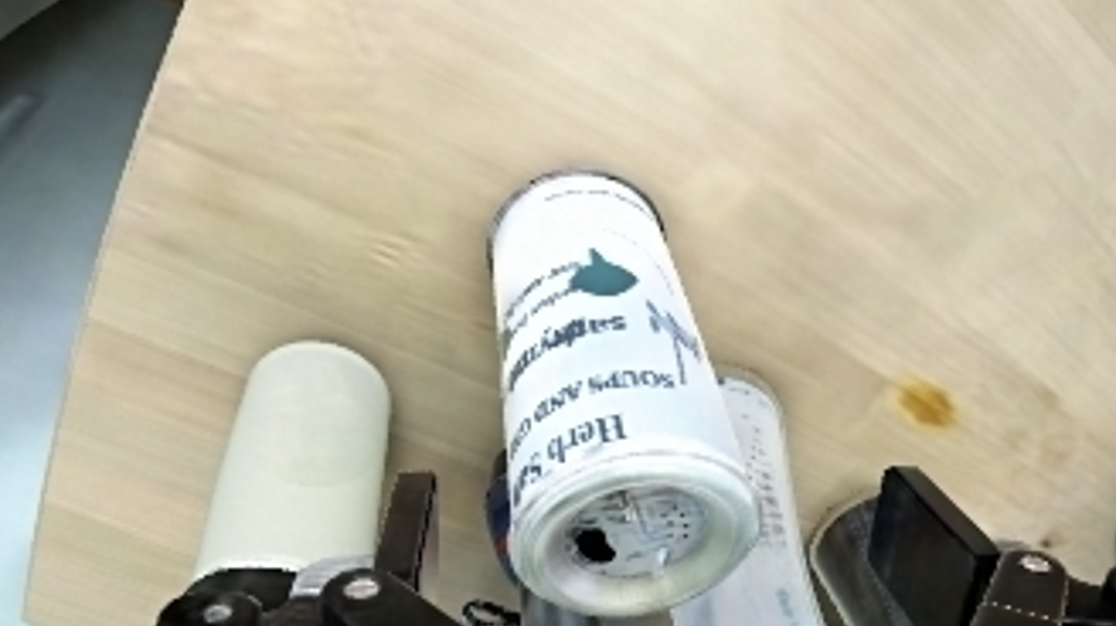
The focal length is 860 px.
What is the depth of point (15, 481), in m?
0.442
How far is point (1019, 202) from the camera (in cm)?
23.2
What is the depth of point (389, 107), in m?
0.212
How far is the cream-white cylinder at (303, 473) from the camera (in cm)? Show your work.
Physical size: about 4.5 cm
Edges: (224, 455), (380, 491)
Size in the image = sqrt((380 - 224)^2 + (491 - 455)^2) = 160 px
Depth = focal length * physical size / size in the image = 860 * 4.5 / 160 = 24.2 cm
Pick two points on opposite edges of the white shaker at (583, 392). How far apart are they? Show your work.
Physical size: about 4.5 cm
Edges: (504, 398), (717, 383)
Size in the image = sqrt((717 - 504)^2 + (398 - 383)^2) = 214 px
